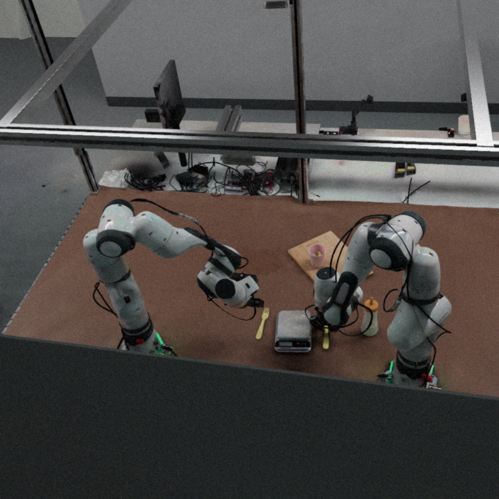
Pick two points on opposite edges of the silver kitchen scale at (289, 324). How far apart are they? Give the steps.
Physical size ≈ 14.6 cm
Edge pixels: (275, 330), (311, 331)
Apparent size = √((311 − 275)² + (331 − 330)²) = 36 px
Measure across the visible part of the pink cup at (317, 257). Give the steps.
Physical size ≈ 10.2 cm
Edge pixels: (317, 244), (317, 267)
Apparent size = 267 − 244 = 23 px
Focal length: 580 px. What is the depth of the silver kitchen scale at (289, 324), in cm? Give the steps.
Distance = focal length × physical size / apparent size = 580 × 14.6 / 36 = 235.2 cm
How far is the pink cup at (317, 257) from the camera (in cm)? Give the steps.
Distance = focal length × physical size / apparent size = 580 × 10.2 / 23 = 257.2 cm
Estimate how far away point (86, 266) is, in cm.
276.3
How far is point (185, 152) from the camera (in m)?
1.369
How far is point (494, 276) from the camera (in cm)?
247.2
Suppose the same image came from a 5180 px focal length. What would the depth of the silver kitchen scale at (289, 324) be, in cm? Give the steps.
Distance = focal length × physical size / apparent size = 5180 × 14.6 / 36 = 2100.8 cm
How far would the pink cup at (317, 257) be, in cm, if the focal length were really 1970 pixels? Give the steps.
Distance = focal length × physical size / apparent size = 1970 × 10.2 / 23 = 873.7 cm
